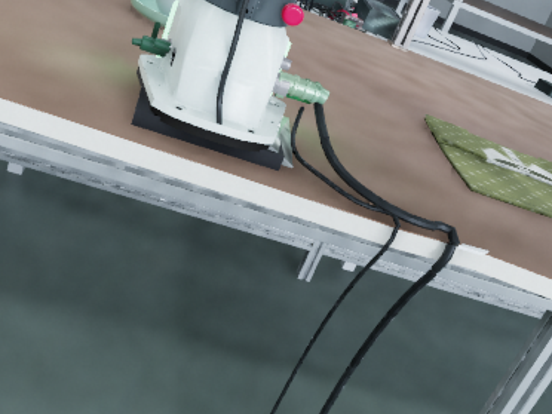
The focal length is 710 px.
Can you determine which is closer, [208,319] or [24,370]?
[24,370]

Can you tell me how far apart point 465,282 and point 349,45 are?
90.2 cm

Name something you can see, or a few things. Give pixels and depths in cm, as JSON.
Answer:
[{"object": "green polka-dot cloth", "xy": [509, 181], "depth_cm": 108.8}]

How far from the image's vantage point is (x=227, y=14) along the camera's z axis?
0.77 metres

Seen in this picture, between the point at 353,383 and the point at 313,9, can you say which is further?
the point at 313,9

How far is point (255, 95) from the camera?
758mm

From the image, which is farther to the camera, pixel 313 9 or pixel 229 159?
pixel 313 9

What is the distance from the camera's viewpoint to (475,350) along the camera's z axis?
6.934 ft

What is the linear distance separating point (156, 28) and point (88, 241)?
1.13 metres

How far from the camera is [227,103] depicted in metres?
0.75

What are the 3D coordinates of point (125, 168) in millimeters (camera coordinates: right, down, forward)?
(-164, -42, 773)

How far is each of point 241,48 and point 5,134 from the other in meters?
0.26

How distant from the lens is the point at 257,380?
161.8cm

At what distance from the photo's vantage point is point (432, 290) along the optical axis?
93.39 inches

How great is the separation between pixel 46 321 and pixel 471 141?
0.96 m

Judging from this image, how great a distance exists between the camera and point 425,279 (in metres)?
0.80

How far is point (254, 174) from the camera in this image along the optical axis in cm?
75.2

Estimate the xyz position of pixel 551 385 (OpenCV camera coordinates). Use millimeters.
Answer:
(827, 535, 2100)
